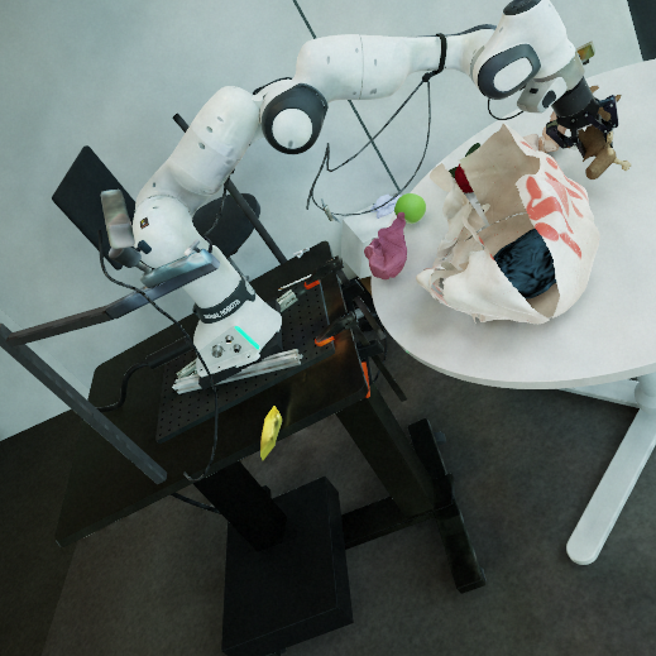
Tell me the distance from the camera to the cream bag at pixel [472, 264]. Report lengths in m.
1.17 meters
Tell me the distance from the camera to the brown branching toy at pixel [603, 151]. Report lengths in m.
1.35 meters
Tell me the distance from the camera to the point at [172, 167]. Report lengths in m.
1.27 meters
